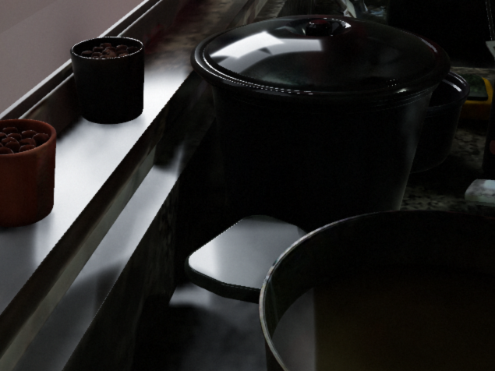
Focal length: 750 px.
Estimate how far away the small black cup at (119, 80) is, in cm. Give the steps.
Physical span ≈ 4.5 cm
Edge pixels: (75, 80), (144, 80)
Span in the image = 144 - 75 = 69 px
Depth = focal length · physical span / span in the image = 750 · 4.5 / 69 = 48.9 cm
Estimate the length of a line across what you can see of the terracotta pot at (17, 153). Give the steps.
Physical span ≈ 5.8 cm
Edge pixels: (8, 120), (8, 227)
Span in the image = 227 - 120 = 107 px
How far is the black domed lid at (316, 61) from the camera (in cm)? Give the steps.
Physical span ≈ 18.2 cm
Edge pixels: (190, 61), (450, 61)
Span in the image = 450 - 190 = 260 px
Depth = focal length · physical span / span in the image = 750 · 18.2 / 260 = 52.5 cm
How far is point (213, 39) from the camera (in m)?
0.595
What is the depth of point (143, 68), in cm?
49.4
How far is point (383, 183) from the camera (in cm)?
53.6
